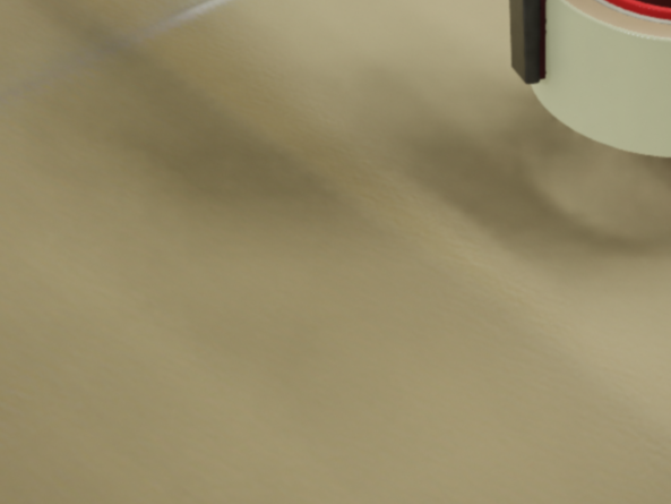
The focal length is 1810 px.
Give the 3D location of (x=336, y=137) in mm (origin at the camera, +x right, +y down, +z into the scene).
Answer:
(0, -44, 693)

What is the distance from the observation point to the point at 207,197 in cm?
66.3

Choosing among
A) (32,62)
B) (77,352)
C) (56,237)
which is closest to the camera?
(77,352)

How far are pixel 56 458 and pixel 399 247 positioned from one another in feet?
0.50

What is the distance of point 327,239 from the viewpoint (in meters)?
0.65

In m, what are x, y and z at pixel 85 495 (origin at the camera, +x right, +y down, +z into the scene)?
(-0.077, 0.075, 0.557)

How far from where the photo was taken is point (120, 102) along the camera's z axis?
70.2cm

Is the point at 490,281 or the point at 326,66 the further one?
the point at 326,66

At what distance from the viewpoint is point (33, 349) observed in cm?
60.2

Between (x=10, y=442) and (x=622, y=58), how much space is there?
237mm

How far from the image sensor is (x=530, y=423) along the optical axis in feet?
1.93

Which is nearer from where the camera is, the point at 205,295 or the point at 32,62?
the point at 205,295

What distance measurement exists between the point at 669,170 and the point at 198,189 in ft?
0.59

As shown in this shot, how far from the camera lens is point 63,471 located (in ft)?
1.85

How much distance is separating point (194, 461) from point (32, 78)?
0.21m

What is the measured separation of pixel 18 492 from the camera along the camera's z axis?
55.6cm

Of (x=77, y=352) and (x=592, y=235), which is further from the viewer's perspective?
(x=592, y=235)

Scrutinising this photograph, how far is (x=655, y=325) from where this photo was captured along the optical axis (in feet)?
2.05

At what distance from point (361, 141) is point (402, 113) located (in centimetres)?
2.4

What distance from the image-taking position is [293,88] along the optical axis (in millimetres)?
714

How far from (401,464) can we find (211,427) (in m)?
0.06

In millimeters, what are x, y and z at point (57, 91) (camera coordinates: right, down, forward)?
(-109, -63, 706)

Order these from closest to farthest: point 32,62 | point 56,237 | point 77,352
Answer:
point 77,352 < point 56,237 < point 32,62
